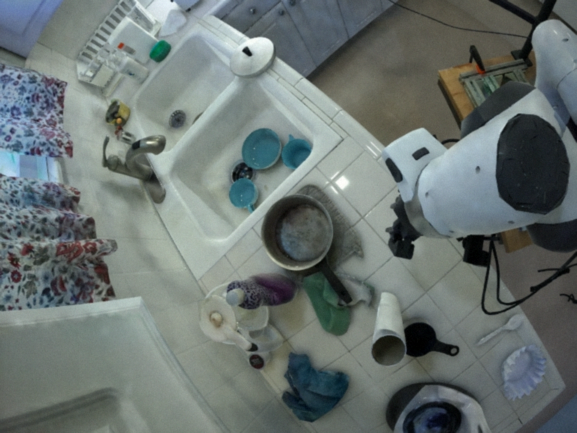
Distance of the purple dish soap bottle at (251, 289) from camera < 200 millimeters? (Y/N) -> N
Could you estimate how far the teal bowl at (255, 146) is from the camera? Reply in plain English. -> Roughly 956 millimeters from the viewpoint.
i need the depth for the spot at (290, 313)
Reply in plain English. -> Roughly 645 millimeters.
